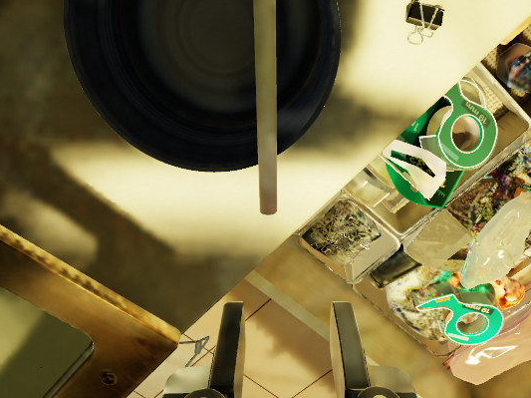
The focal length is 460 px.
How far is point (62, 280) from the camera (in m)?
0.216
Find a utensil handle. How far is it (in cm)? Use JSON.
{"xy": [268, 176], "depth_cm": 19.4}
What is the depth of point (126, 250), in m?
0.287
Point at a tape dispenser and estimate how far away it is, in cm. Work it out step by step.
Position in the image: (482, 325)
Opposite edges: (412, 300), (502, 327)
Apparent span = √((502 − 412)² + (327 − 300)²) = 94 px
Real span ≈ 9.6 cm
Depth = focal length × real span ÷ apparent span = 460 × 9.6 ÷ 94 = 47.0 cm
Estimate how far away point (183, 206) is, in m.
0.270
